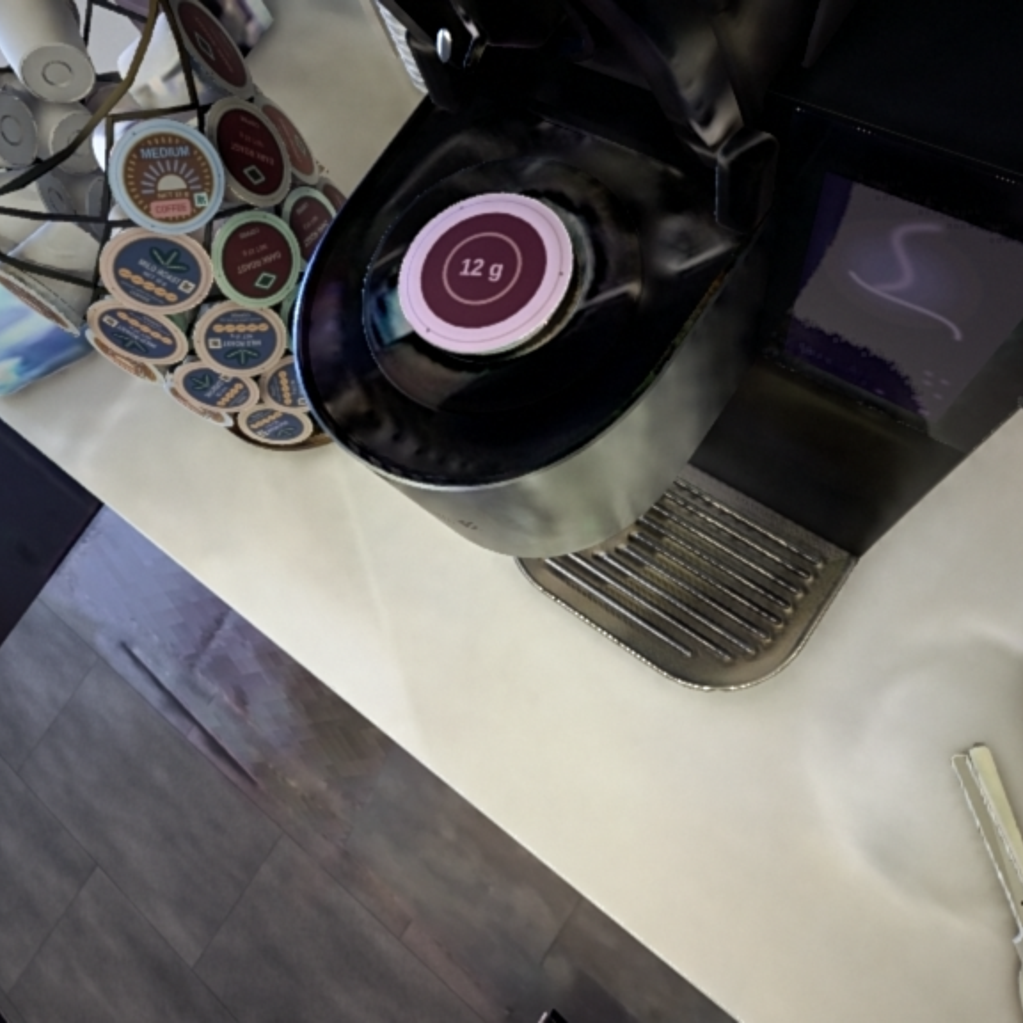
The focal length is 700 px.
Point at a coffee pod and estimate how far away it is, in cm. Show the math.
Position in the image: (169, 199)
Edges: (166, 117), (166, 233)
Span in the image = 233 - 117 = 116 px
Physical span ~ 5.1 cm
Distance = focal length * physical span / span in the image = 700 * 5.1 / 116 = 30.8 cm
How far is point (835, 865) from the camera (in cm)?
39.2
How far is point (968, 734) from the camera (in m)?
0.394
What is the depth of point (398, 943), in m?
1.259
